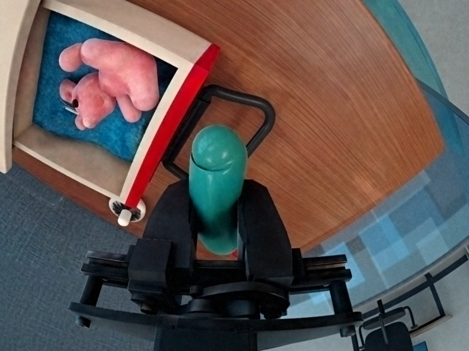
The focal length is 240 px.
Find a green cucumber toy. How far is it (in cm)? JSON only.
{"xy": [209, 170], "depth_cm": 8.0}
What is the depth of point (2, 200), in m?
0.202
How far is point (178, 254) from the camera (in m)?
0.073
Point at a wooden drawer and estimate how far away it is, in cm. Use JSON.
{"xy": [171, 40], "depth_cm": 10.9}
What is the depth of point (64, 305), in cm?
19.4
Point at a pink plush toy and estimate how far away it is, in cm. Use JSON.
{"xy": [140, 88], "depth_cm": 10.5}
